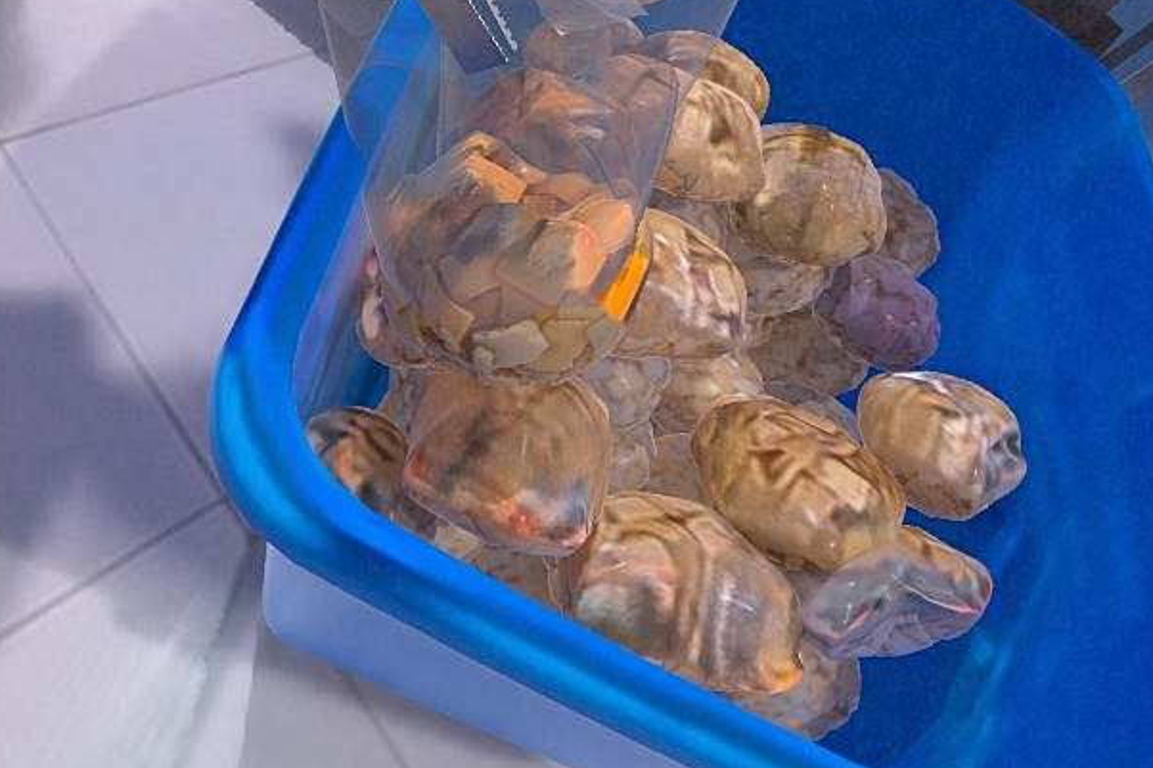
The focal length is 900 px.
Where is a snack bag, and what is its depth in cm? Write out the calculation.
Position in the image: (552, 447)
Edge pixels: (410, 447), (610, 472)
Apparent size = sqrt((610 - 410)**2 + (472 - 447)**2) = 202 px
Actual size ~ 11.0 cm
Distance from the camera = focal length * actual size / apparent size = 900 * 11.0 / 202 = 49.0 cm
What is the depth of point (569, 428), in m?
0.464
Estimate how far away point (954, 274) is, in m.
0.839
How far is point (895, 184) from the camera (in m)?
0.820
